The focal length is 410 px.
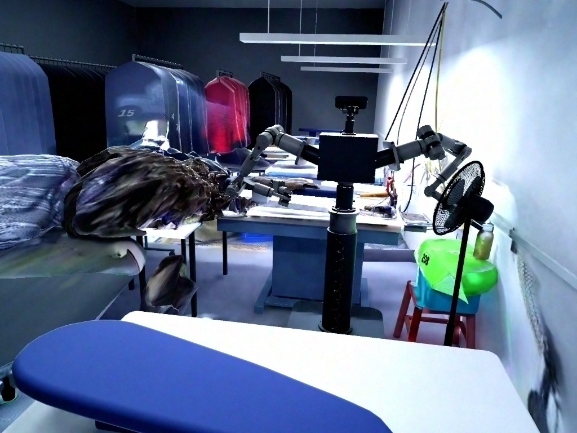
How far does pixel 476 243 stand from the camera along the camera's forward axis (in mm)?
2124

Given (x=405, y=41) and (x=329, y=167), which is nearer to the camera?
(x=329, y=167)

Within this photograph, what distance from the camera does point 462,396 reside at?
1.053 m

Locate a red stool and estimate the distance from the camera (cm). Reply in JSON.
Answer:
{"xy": [416, 316], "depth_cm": 221.2}

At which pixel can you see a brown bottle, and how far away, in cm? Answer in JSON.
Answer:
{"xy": [484, 238], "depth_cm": 209.0}

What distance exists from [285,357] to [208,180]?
1619mm

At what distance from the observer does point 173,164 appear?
95.21 inches

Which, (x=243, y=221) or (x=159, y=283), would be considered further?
(x=243, y=221)

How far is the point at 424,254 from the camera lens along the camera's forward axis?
7.645 feet

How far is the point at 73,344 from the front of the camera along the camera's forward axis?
95.3cm

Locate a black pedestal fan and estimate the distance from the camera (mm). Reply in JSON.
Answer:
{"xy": [471, 203], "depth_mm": 1795}

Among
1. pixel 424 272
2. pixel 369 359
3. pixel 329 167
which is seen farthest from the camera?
pixel 424 272

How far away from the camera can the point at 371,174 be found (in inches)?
76.43

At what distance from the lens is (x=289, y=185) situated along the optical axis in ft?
8.608

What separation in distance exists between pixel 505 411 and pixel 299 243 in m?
1.936

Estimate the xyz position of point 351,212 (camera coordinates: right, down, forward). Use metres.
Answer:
(0.313, -0.018, 2.042)

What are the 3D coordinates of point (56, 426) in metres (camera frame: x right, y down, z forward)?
(-0.513, 0.465, 0.915)

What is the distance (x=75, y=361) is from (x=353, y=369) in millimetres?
694

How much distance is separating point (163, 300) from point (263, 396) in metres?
1.822

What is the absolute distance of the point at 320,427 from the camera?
739 millimetres
